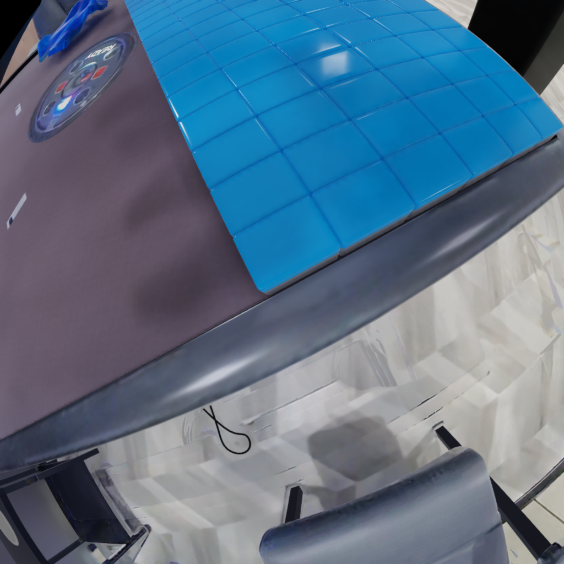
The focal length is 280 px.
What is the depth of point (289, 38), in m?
0.18
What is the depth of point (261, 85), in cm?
17.5
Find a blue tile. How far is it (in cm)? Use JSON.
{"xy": [291, 240], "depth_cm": 15.3}
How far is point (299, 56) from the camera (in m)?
0.18
